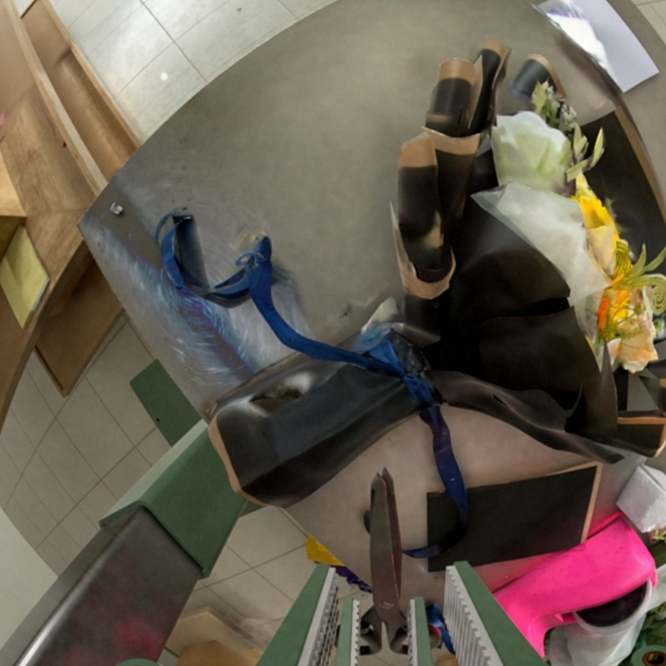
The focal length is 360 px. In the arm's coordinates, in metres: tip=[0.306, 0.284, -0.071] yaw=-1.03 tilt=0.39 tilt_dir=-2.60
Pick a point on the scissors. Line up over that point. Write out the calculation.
Scissors: at (389, 540)
Spot straight below the gripper: (391, 556)
Offset right in the image ≈ -0.001 m
Offset up in the image ≈ 0.012 m
Image right, in the arm's axes = (cos(yaw), sin(yaw)) = (cos(-1.03), sin(-1.03)) = (0.515, -0.857)
Image up, in the arm's axes = (-sin(yaw), cos(yaw)) = (0.857, 0.515)
Move = offset right × image right + offset up × image up = -0.001 × (0.515, -0.857) + 0.012 × (0.857, 0.515) = (0.010, 0.007) m
Target = tip + move = (0.306, 0.284) + (0.010, 0.007) = (0.316, 0.291) m
Distance to move = √(0.010² + 0.007²) = 0.012 m
Lined up to begin with (within 0.02 m)? 0.012 < 0.02, so yes
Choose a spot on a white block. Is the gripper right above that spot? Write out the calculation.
White block: at (645, 503)
Spot straight below the gripper: (391, 556)
Offset right in the image ≈ 0.269 m
Offset up in the image ≈ -0.107 m, after correcting for the viewing angle (in raw pixels, the point is above the landing spot)
Image right, in the arm's axes = (cos(yaw), sin(yaw)) = (cos(-1.03), sin(-1.03)) = (0.515, -0.857)
Image up, in the arm's axes = (-sin(yaw), cos(yaw)) = (0.857, 0.515)
Move = offset right × image right + offset up × image up = 0.269 × (0.515, -0.857) + (-0.107) × (0.857, 0.515) = (0.047, -0.286) m
Target = tip + move = (0.306, 0.284) + (0.047, -0.286) = (0.353, -0.002) m
Distance to move = √(0.047² + (-0.286)²) = 0.290 m
Lined up (within 0.02 m)? 0.290 ≥ 0.02, so no
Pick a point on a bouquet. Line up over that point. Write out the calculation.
Bouquet: at (560, 284)
Spot straight below the gripper: (391, 556)
Offset right in the image ≈ 0.082 m
Offset up in the image ≈ 0.104 m
Image right, in the arm's axes = (cos(yaw), sin(yaw)) = (cos(-1.03), sin(-1.03)) = (0.515, -0.857)
Image up, in the arm's axes = (-sin(yaw), cos(yaw)) = (0.857, 0.515)
Move = offset right × image right + offset up × image up = 0.082 × (0.515, -0.857) + 0.104 × (0.857, 0.515) = (0.131, -0.017) m
Target = tip + move = (0.306, 0.284) + (0.131, -0.017) = (0.437, 0.267) m
Distance to move = √(0.131² + (-0.017)²) = 0.132 m
Lined up to begin with (within 0.02 m)? 0.132 ≥ 0.02, so no
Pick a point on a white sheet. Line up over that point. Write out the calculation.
White sheet: at (586, 23)
Spot straight below the gripper: (391, 556)
Offset right in the image ≈ 0.170 m
Offset up in the image ≈ 0.340 m
Image right, in the arm's axes = (cos(yaw), sin(yaw)) = (cos(-1.03), sin(-1.03)) = (0.515, -0.857)
Image up, in the arm's axes = (-sin(yaw), cos(yaw)) = (0.857, 0.515)
Move = offset right × image right + offset up × image up = 0.170 × (0.515, -0.857) + 0.340 × (0.857, 0.515) = (0.379, 0.029) m
Target = tip + move = (0.306, 0.284) + (0.379, 0.029) = (0.685, 0.313) m
Distance to move = √(0.379² + 0.029²) = 0.380 m
Lined up to begin with (within 0.02 m)? 0.380 ≥ 0.02, so no
